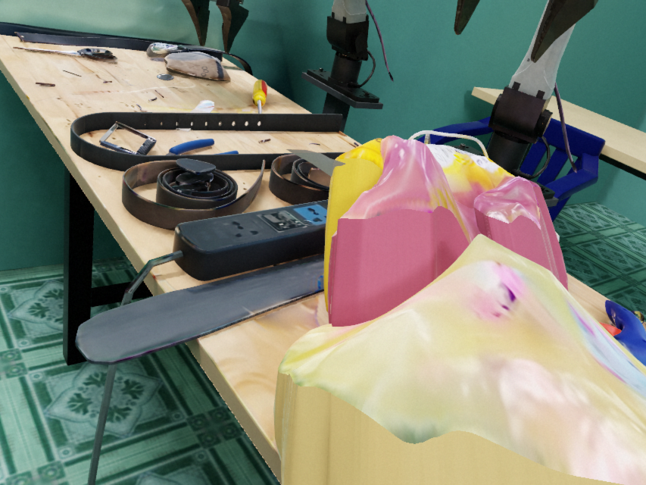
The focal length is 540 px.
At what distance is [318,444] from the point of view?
0.276 metres

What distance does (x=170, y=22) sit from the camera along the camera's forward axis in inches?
47.13

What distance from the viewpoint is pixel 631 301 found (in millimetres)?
1913

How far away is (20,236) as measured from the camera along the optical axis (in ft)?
4.139

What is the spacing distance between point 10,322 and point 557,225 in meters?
2.145

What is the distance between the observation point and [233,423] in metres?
1.042

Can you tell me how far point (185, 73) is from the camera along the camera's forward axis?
103.7cm

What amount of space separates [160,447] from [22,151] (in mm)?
688

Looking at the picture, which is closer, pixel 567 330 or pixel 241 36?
pixel 567 330

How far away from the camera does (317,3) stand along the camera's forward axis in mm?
1368

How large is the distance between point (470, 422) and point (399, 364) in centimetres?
4.7

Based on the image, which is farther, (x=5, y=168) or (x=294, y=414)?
(x=5, y=168)

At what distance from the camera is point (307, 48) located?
4.655ft

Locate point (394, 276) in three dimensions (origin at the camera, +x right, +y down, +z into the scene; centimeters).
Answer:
(5.6, 2.7, 42.1)

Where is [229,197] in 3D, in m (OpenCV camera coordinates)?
(-0.099, -0.048, 0.581)

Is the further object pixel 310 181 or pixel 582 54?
pixel 582 54

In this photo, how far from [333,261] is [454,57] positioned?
4.867 ft
